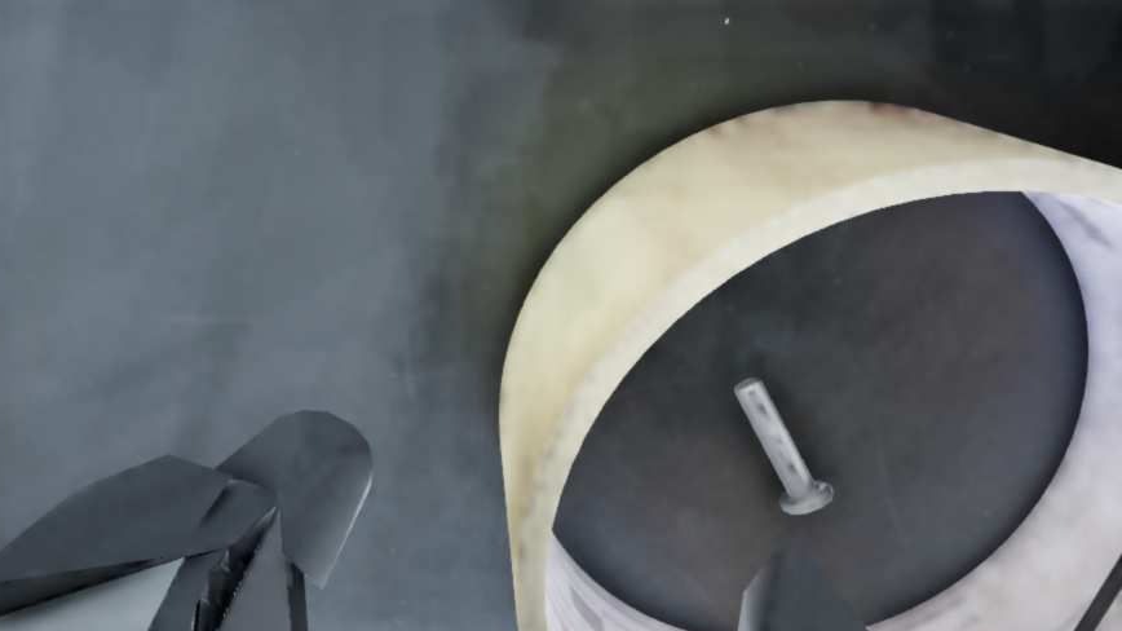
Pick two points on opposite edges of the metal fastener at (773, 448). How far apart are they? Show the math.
Real size ≈ 2.1 cm
Opposite edges: (734, 388), (814, 510)
Size in pixels = √((814 - 734)² + (510 - 388)²) = 146 px
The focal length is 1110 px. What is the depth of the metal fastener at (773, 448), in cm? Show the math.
Depth = focal length × real size / size in pixels = 1110 × 2.1 / 146 = 16.0 cm
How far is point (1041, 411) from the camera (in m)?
0.16
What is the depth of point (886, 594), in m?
0.17
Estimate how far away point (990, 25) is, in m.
0.14
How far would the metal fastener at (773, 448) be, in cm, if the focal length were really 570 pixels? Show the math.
Depth = focal length × real size / size in pixels = 570 × 2.1 / 146 = 8.2 cm
